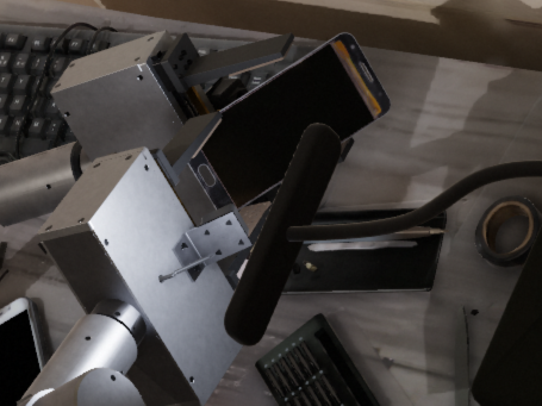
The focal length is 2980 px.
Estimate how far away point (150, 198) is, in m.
1.89
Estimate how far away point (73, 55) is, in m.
2.37
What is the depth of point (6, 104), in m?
2.37
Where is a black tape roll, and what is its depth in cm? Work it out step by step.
Pixel: (498, 262)
Edge pixels: (491, 265), (522, 196)
Span in the image = √((522 − 491)² + (265 − 196)²) = 76 px
Physical span ≈ 5.4 cm
Distance = focal length × physical span ÷ span in the image = 2980 × 5.4 ÷ 76 = 211.7 cm
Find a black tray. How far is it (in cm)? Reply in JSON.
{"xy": [392, 272], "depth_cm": 213.7}
